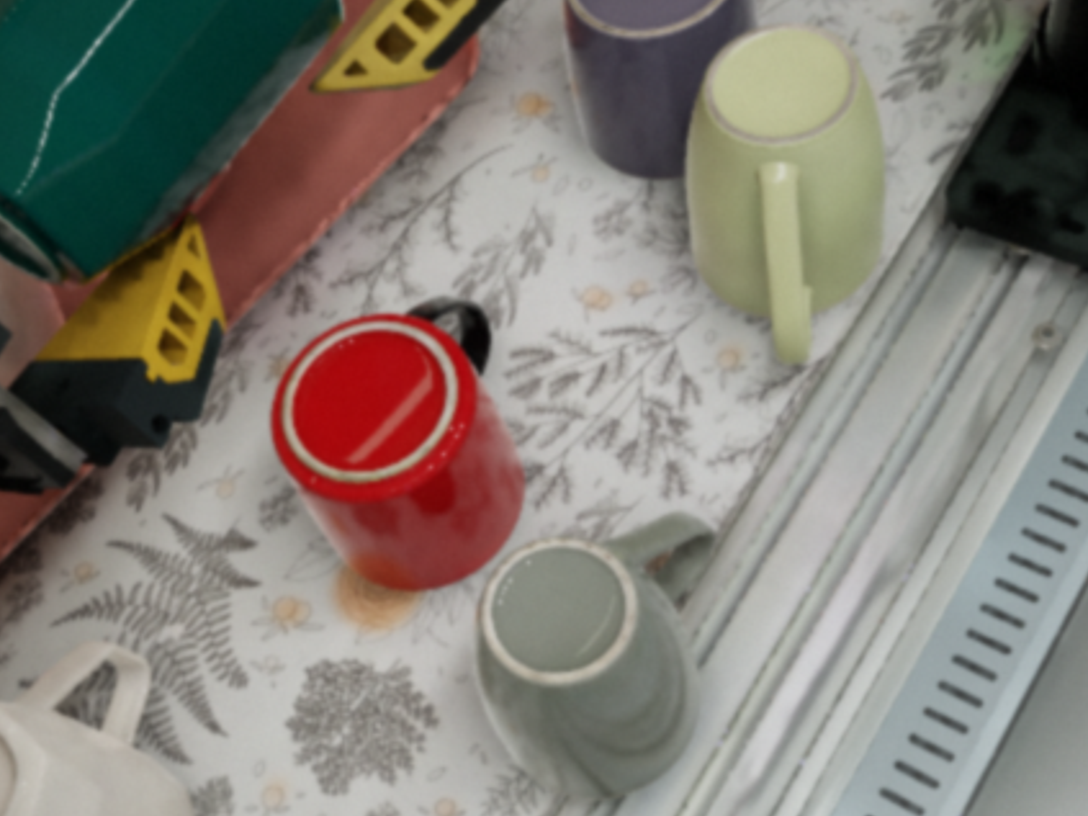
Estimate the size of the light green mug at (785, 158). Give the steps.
True size ≈ 13.1 cm
Edge pixels: (785, 23), (785, 365)
Apparent size = 365 − 23 = 342 px
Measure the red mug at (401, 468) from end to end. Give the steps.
True size ≈ 11.5 cm
Edge pixels: (366, 316), (429, 588)
Apparent size = √((429 − 366)² + (588 − 316)²) = 279 px
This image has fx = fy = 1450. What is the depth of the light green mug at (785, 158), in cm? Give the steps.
Distance from the camera = focal length × true size ÷ apparent size = 1450 × 13.1 ÷ 342 = 55.5 cm
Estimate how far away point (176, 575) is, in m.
0.638
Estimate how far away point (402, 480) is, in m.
0.535
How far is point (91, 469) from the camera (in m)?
0.667
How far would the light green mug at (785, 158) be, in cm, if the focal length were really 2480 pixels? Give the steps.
Distance from the camera = focal length × true size ÷ apparent size = 2480 × 13.1 ÷ 342 = 95.0 cm
